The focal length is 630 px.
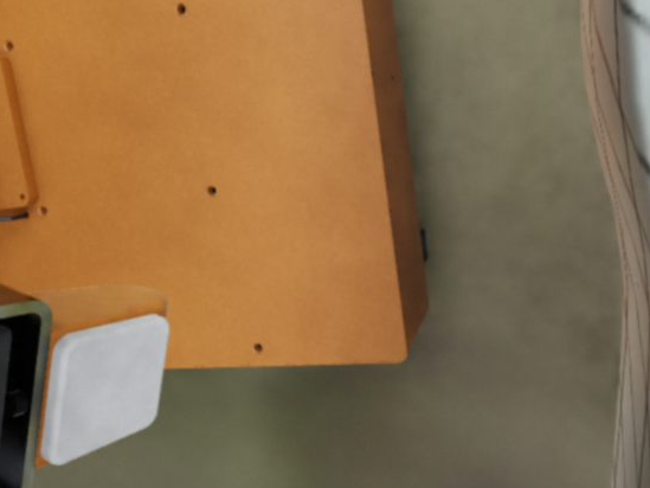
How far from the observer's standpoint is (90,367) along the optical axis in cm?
10.7

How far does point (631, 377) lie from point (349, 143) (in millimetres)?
405

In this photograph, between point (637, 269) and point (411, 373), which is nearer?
point (637, 269)

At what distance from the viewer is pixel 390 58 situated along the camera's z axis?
67.9 cm

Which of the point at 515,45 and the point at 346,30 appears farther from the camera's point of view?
the point at 515,45

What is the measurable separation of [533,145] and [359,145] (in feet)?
1.183

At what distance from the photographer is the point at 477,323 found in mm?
937

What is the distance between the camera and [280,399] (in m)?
1.067

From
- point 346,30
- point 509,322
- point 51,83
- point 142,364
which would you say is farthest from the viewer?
point 509,322

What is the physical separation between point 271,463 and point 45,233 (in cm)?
57.6

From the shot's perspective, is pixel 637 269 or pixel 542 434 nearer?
pixel 637 269

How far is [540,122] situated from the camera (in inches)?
33.47

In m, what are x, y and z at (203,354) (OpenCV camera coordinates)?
(-0.136, 0.123, 0.713)

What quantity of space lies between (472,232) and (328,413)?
38.6cm

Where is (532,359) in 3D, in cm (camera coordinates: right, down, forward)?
(30.5, 17.0, 92.3)

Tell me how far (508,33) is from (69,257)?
632 mm

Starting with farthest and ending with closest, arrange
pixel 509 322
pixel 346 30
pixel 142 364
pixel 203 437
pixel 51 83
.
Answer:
pixel 203 437 → pixel 509 322 → pixel 51 83 → pixel 346 30 → pixel 142 364

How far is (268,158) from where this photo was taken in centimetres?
64.0

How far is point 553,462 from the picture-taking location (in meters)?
0.946

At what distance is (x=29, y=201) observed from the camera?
2.377 ft

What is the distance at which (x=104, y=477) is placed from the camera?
1.218m

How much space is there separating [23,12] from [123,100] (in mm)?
153

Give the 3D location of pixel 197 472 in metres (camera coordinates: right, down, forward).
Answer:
(-0.228, 0.407, 1.150)
